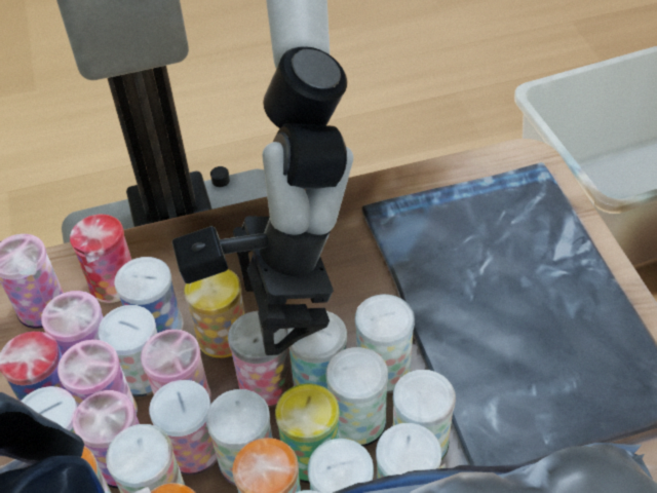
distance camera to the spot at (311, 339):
93.1 centimeters
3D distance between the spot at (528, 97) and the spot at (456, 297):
107.6 centimeters
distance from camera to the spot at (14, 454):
74.7 centimeters
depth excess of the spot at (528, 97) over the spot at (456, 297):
95.5 centimeters
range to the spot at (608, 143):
224.3 centimeters
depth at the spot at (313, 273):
85.2 centimeters
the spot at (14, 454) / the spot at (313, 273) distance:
30.5 centimeters
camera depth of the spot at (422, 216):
115.3 centimeters
